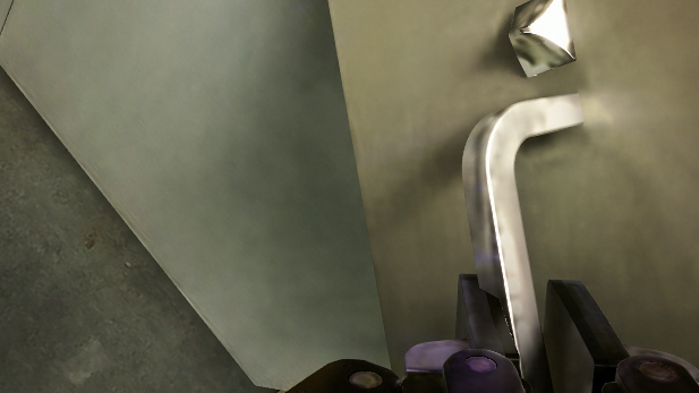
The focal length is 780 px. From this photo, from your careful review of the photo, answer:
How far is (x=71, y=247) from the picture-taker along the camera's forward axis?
3.863 ft

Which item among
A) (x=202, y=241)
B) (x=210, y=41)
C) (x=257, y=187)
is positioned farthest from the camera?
(x=202, y=241)

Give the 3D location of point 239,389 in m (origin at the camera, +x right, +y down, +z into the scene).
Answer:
(-0.181, 0.317, 1.281)

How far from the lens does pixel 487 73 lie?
0.639 feet

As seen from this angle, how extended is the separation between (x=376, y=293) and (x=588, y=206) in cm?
54.7

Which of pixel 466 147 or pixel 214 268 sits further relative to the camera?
pixel 214 268

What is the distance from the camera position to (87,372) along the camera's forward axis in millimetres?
1165

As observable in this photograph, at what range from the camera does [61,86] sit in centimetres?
94.2

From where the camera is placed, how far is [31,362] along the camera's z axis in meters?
1.127

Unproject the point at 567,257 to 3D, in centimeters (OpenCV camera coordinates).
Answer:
(5.0, 1.4, 17.9)

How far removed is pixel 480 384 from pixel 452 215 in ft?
0.322

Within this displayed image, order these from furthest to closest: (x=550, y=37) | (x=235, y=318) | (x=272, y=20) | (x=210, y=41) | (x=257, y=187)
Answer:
(x=235, y=318)
(x=257, y=187)
(x=210, y=41)
(x=272, y=20)
(x=550, y=37)

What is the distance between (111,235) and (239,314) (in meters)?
0.312

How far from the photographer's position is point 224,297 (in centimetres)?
101.5

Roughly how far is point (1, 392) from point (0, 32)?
0.503 meters

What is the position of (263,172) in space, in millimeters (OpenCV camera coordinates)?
(-79, -22, 715)

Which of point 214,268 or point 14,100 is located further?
point 14,100

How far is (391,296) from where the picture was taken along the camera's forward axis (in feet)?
0.799

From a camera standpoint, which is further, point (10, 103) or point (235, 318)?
point (10, 103)

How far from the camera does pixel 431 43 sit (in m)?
0.212

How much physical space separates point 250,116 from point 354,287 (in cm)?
19.1

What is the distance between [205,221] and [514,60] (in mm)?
738

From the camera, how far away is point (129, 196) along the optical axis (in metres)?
1.025
